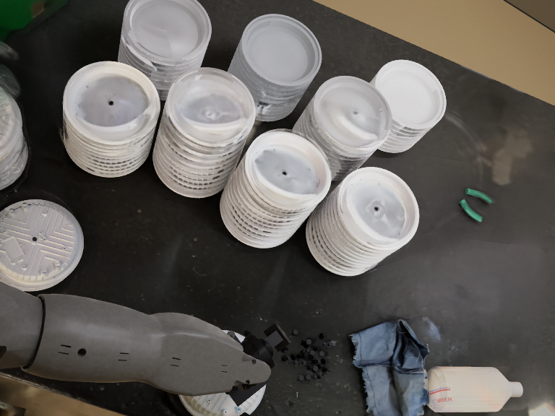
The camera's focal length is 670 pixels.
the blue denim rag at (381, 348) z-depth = 1.35 m
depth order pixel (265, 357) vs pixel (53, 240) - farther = pixel (53, 240)
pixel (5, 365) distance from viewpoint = 0.79 m
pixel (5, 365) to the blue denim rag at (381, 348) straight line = 0.78 m
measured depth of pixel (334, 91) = 1.36 m
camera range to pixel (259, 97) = 1.37 m
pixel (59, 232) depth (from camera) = 1.20 m
